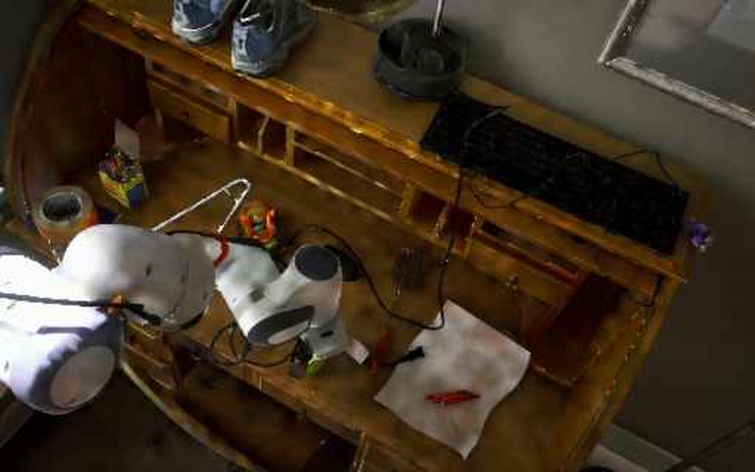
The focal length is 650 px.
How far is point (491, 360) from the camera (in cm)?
136.5
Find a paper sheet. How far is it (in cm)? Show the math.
Position in the image: (487, 351)
Edge pixels: (419, 430), (489, 326)
Apparent span = √((489 - 419)² + (430 - 326)²) = 125 px
Real span ≈ 26.0 cm
Depth = focal length × real span / apparent span = 650 × 26.0 / 125 = 135.2 cm
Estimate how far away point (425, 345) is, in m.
1.369
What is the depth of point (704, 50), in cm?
102.4
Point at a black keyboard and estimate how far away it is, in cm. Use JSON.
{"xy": [642, 199], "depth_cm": 107.9}
